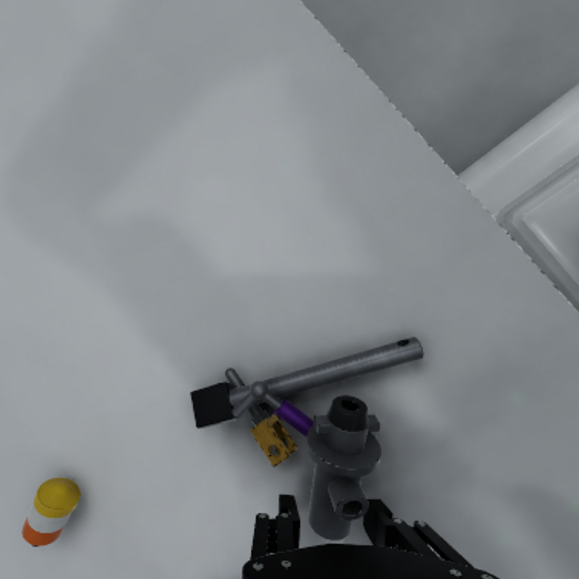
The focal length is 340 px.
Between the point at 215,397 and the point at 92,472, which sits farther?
the point at 92,472

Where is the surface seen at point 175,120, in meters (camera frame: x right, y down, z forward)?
(-0.074, -0.101, 0.221)

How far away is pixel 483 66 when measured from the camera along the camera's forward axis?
2.968ft

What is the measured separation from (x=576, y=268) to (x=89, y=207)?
62.9cm

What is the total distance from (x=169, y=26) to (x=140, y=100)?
4.5 cm

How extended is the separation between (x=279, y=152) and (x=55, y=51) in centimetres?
18.1

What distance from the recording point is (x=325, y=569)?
10.7 cm

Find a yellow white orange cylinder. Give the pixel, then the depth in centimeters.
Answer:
(48, 524), 19.7 centimeters

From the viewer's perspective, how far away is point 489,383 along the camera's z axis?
17.9 centimetres

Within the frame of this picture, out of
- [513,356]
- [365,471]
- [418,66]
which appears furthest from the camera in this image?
[418,66]

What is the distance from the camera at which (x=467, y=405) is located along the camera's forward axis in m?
0.180

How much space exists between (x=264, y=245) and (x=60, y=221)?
0.155 meters

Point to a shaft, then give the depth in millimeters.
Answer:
(357, 368), 176 millimeters

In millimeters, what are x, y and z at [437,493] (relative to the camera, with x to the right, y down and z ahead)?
(79, 114, 179)

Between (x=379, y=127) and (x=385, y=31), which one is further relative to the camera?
(x=385, y=31)

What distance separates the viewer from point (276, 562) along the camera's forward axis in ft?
0.353

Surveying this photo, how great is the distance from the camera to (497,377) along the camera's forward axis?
0.586 feet

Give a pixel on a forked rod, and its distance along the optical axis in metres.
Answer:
(261,431), 0.179 metres

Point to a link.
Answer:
(293,414)

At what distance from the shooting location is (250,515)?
197 mm

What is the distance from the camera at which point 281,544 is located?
0.404 feet
